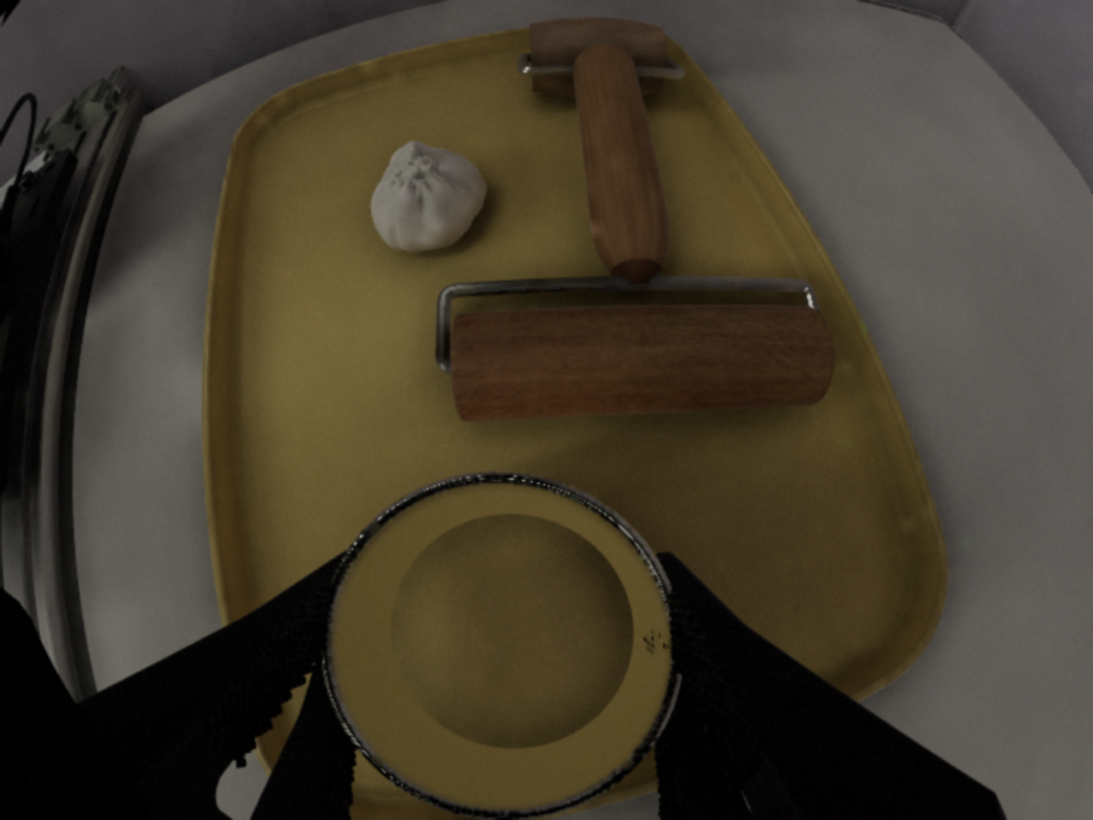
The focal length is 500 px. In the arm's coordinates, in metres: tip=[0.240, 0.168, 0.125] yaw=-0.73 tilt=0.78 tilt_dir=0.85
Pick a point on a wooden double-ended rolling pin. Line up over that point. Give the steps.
Wooden double-ended rolling pin: at (723, 375)
Where the gripper would land: (518, 577)
Offset right in the image ≈ 0.053 m
Offset up in the image ≈ 0.049 m
Image right, in the arm's axes = (cos(yaw), sin(yaw)) = (cos(-0.73), sin(-0.73)) = (0.745, -0.667)
Image up, in the arm's axes = (-sin(yaw), cos(yaw)) = (0.667, 0.745)
Move = offset right * image right + offset up * image up = 0.053 * (0.745, -0.667) + 0.049 * (0.667, 0.745) = (0.072, 0.001) m
New position = tip + move = (0.240, 0.168) + (0.072, 0.001) = (0.312, 0.169) m
Distance to move = sqrt(0.072^2 + 0.001^2) = 0.072 m
Lined up already (within 0.02 m)? 0.072 >= 0.02, so no
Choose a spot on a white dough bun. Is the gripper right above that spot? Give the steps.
White dough bun: at (434, 214)
Where the gripper would land: (518, 577)
Offset right in the image ≈ -0.027 m
Offset up in the image ≈ 0.105 m
Image right, in the arm's axes = (cos(yaw), sin(yaw)) = (cos(-0.73), sin(-0.73)) = (0.745, -0.667)
Image up, in the arm's axes = (-sin(yaw), cos(yaw)) = (0.667, 0.745)
Move = offset right * image right + offset up * image up = -0.027 * (0.745, -0.667) + 0.105 * (0.667, 0.745) = (0.050, 0.096) m
New position = tip + move = (0.240, 0.168) + (0.050, 0.096) = (0.290, 0.264) m
Distance to move = sqrt(0.050^2 + 0.096^2) = 0.108 m
Lined up (within 0.02 m)? 0.108 >= 0.02, so no
